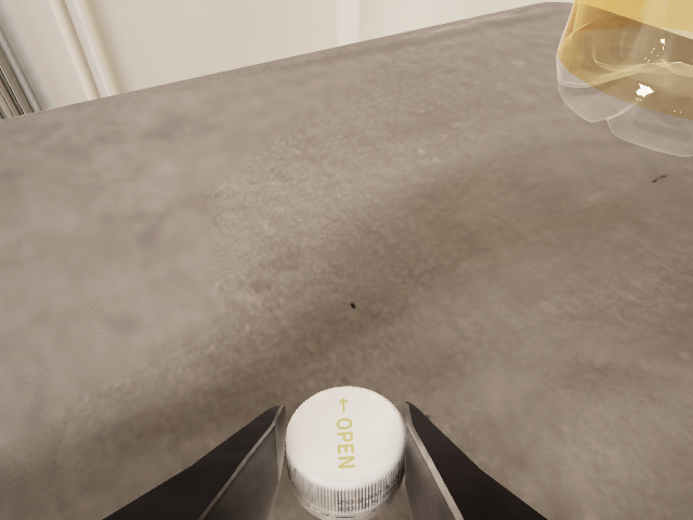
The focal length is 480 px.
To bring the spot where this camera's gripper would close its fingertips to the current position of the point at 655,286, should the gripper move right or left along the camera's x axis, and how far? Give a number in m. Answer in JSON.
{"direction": "right", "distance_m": 0.169}

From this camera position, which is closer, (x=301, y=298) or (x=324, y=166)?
(x=301, y=298)

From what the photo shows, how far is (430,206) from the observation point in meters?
0.315

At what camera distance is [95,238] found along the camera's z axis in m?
0.301

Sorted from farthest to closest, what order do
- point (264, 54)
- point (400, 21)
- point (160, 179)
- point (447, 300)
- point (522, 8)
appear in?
point (264, 54) → point (400, 21) → point (522, 8) → point (160, 179) → point (447, 300)

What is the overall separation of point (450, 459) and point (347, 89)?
1.310 ft

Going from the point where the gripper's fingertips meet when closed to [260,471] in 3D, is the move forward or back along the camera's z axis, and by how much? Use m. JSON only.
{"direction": "back", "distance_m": 0.027}

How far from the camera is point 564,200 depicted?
12.41 inches

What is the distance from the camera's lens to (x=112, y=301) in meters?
0.263

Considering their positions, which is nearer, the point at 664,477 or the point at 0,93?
the point at 664,477

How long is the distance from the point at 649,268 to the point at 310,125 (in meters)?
0.266

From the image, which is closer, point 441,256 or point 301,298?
point 301,298

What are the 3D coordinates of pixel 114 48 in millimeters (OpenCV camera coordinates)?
(-430, -393, 919)

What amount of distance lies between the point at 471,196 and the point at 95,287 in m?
0.234

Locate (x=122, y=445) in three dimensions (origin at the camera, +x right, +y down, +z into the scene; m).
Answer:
(-0.092, 0.077, 0.204)

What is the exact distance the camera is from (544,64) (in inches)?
18.80

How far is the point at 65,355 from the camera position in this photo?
0.238 metres

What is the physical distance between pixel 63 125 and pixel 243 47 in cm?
71.0

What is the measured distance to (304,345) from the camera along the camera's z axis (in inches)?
9.36

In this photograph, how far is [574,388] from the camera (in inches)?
8.46

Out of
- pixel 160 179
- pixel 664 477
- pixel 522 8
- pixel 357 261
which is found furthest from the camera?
pixel 522 8

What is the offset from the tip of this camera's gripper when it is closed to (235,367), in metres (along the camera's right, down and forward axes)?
(-0.052, 0.007, 0.095)

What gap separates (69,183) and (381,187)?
0.710 feet

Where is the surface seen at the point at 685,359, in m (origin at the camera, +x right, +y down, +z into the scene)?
(0.162, 0.047, 0.224)

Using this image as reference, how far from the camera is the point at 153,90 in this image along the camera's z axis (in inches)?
17.76

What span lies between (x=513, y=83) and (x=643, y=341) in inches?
11.69

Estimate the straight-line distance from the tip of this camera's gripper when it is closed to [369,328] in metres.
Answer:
0.110
